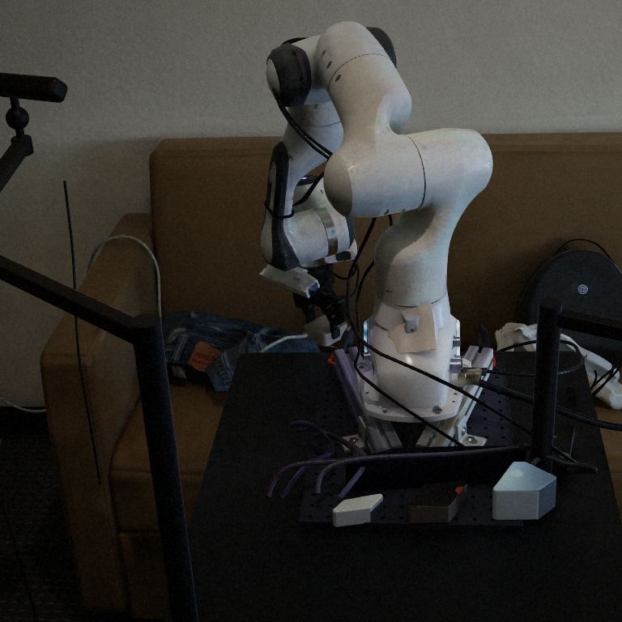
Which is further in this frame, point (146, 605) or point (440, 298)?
point (146, 605)

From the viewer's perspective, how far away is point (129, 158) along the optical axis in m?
2.824

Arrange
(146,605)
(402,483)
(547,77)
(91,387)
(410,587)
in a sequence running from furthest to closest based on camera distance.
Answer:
(547,77) > (146,605) > (91,387) > (402,483) > (410,587)

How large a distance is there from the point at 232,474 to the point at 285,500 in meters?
0.110

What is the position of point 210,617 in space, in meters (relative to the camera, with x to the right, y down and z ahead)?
(-0.127, 0.390, 1.485)

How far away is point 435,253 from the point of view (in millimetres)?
1720

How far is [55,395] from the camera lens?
223.7 centimetres

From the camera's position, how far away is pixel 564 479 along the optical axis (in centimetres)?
170.1

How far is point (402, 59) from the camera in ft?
8.691

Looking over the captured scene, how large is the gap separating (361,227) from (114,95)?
671mm

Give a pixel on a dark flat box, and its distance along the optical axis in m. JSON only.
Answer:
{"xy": [432, 504], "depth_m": 1.602}

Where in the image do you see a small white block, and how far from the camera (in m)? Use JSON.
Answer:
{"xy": [530, 490], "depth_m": 1.589}

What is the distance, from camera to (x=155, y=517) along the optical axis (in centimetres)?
235.4

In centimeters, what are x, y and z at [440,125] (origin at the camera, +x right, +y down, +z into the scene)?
(30.0, -43.2, 271.4)

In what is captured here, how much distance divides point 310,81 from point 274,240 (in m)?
0.381

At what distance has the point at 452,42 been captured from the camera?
262.0 cm

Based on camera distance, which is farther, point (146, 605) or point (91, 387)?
point (146, 605)

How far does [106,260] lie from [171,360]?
271mm

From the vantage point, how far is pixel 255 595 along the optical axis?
151.7 cm
